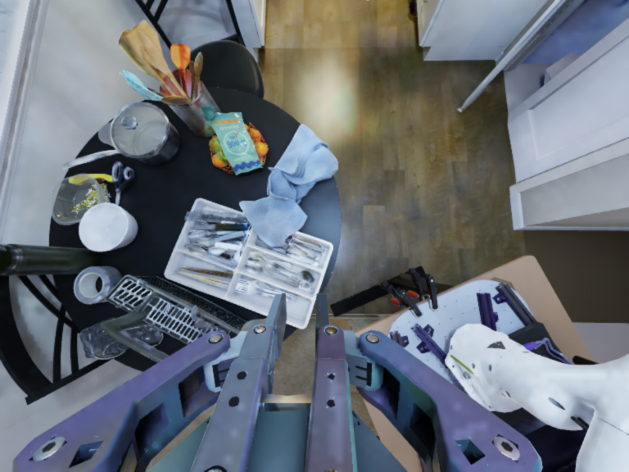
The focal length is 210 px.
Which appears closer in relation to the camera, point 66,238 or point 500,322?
point 500,322

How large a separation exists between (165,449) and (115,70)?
2188mm

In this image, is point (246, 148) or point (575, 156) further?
point (575, 156)

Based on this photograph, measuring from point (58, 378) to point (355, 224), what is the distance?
1464mm

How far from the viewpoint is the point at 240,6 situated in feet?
4.35

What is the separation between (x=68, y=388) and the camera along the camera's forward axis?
2.937 feet

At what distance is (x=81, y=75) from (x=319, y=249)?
1288 millimetres

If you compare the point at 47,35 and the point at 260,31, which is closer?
the point at 47,35

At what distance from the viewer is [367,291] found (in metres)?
1.42

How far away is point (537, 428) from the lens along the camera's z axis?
614mm

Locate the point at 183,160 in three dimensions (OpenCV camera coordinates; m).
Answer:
(-0.495, -0.285, 0.807)

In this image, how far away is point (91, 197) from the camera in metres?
0.78

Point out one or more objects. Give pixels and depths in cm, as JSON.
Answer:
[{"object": "utensil holder", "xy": [197, 100], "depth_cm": 66.9}, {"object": "light blue towel", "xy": [296, 179], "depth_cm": 73.9}, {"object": "white cutlery tray", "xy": [296, 319], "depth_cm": 71.1}, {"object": "grey tape roll", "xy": [92, 273], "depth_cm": 70.9}, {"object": "grey dishwasher cutlery basket", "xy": [139, 312], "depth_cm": 59.1}]

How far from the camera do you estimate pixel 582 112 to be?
112.6cm

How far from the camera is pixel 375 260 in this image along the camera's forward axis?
1.47m

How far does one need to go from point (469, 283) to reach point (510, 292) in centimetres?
10.7

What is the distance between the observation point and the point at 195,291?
2.441 ft

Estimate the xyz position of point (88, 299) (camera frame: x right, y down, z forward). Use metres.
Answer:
(-0.735, 0.207, 0.698)
